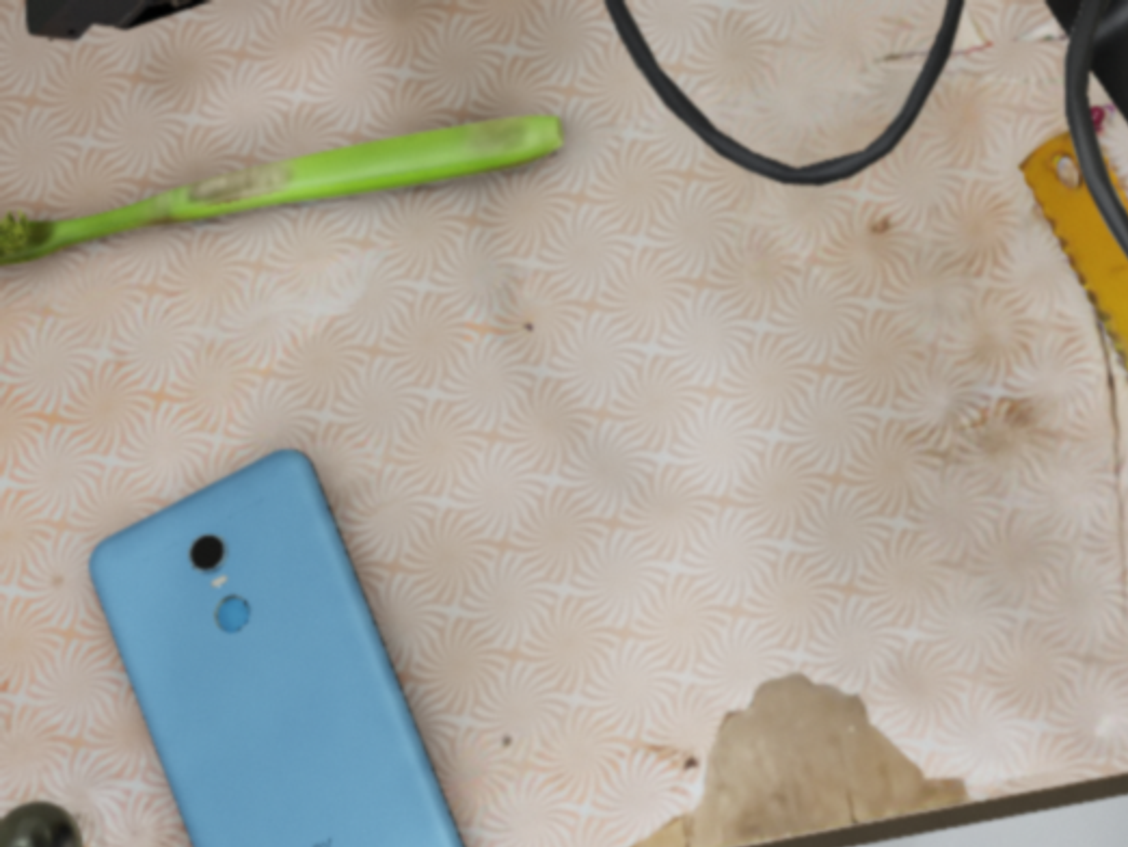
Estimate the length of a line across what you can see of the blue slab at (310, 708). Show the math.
Real size: about 7.5 cm
Edges: (162, 767), (397, 674)
Size in the image = sqrt((397 - 162)^2 + (767 - 674)^2) = 253 px
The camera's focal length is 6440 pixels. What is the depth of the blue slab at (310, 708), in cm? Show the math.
Depth = focal length * real size / size in the image = 6440 * 7.5 / 253 = 190.9 cm
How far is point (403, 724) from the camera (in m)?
1.86
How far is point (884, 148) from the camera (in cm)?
166.5
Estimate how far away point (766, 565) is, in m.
1.84
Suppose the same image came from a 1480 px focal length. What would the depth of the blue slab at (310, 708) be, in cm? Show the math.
Depth = focal length * real size / size in the image = 1480 * 7.5 / 253 = 43.9 cm
